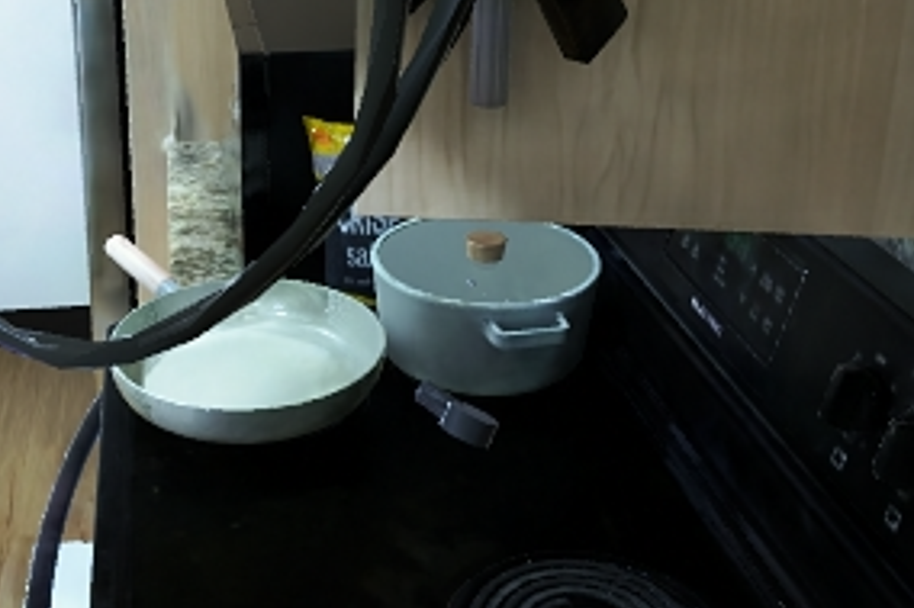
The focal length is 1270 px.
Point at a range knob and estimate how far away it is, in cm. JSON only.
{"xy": [851, 397], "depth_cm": 91.4}
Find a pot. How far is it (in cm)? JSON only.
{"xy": [429, 336], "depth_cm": 129.8}
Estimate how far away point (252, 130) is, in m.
1.59
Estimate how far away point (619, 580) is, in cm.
104.5
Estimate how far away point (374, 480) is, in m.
1.20
